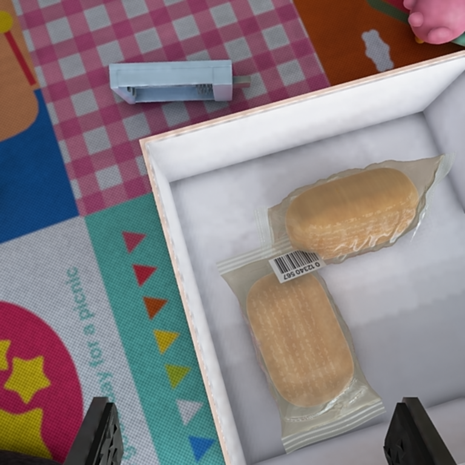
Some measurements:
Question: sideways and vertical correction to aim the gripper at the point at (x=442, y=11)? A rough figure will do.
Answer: 5 inches right / 5 inches up.

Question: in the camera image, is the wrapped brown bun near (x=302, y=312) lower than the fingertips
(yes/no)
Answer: No.

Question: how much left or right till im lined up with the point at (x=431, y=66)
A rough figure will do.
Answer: 4 inches right.

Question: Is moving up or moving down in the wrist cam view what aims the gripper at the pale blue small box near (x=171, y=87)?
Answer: Up.

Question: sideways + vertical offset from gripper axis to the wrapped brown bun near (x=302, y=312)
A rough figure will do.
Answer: 1 inch right / 1 inch down.

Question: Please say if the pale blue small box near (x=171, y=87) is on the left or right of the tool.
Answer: Left.

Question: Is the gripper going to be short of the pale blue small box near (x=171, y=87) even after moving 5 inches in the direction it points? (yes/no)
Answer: Yes.

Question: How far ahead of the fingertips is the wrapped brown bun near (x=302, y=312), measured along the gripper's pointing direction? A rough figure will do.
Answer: 3 inches.

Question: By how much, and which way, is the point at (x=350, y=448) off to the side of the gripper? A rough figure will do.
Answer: 2 inches right.

